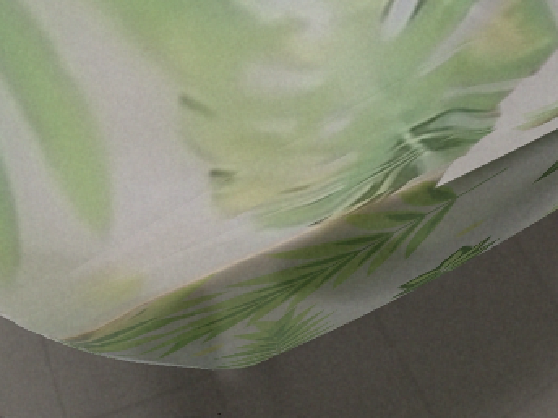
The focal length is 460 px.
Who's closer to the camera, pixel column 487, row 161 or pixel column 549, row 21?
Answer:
It's pixel column 549, row 21.
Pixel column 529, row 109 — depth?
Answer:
Somewhere near 25 centimetres.
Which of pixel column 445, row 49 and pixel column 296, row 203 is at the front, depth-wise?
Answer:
pixel column 445, row 49
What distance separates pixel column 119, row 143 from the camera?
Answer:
Close to 16 centimetres.
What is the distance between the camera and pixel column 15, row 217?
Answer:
Estimated at 18 centimetres.
